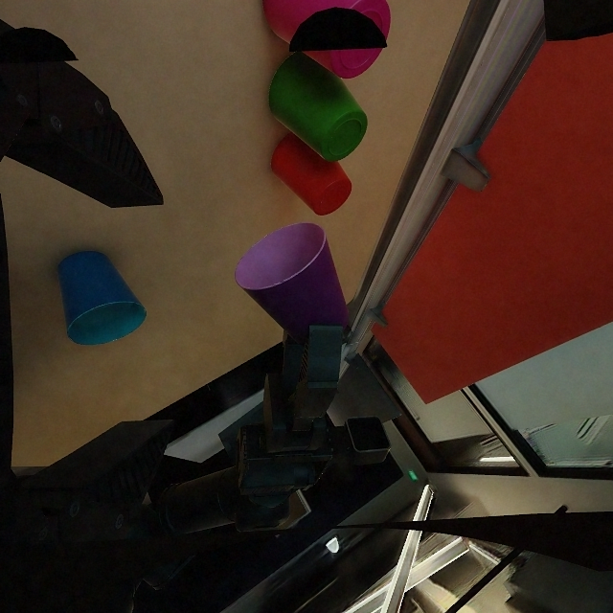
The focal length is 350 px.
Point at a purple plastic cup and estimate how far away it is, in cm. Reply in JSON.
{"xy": [288, 257], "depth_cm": 30.3}
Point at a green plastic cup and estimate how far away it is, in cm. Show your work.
Pixel: (316, 103)
Opposite edges: (275, 71), (359, 141)
Span in the image = sqrt((359 - 275)**2 + (141 - 71)**2) = 109 px
Physical span ~ 10.3 cm
Depth = focal length * physical span / span in the image = 350 * 10.3 / 109 = 33.1 cm
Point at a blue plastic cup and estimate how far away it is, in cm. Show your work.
Pixel: (90, 272)
Opposite edges: (94, 251), (109, 341)
Span in the image = sqrt((109 - 94)**2 + (341 - 251)**2) = 91 px
Physical span ~ 10.3 cm
Depth = focal length * physical span / span in the image = 350 * 10.3 / 91 = 39.6 cm
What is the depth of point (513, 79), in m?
0.478
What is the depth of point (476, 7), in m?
0.408
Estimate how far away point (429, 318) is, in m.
0.877
